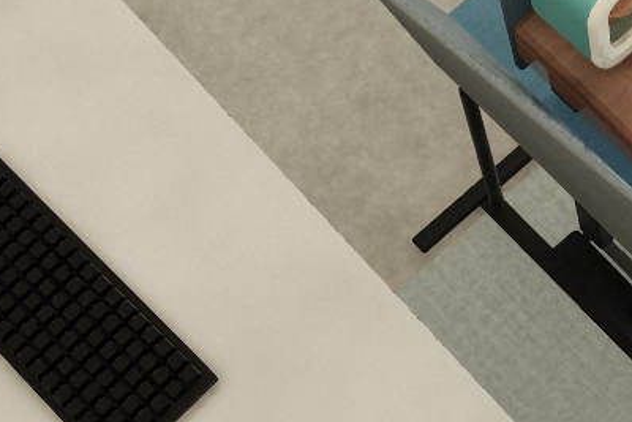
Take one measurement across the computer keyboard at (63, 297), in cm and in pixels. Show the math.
Physical span: about 13.0 cm
Endpoints: (3, 358), (101, 260)
Apparent span = sqrt((101 - 3)^2 + (358 - 260)^2) = 139 px
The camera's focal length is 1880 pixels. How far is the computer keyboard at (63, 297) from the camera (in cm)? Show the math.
Distance = focal length * physical span / apparent span = 1880 * 13.0 / 139 = 175.8 cm
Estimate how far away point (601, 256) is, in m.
2.567
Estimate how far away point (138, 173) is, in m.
1.911
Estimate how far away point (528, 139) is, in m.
2.054
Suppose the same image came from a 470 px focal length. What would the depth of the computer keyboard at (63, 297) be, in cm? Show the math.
Distance = focal length * physical span / apparent span = 470 * 13.0 / 139 = 44.0 cm
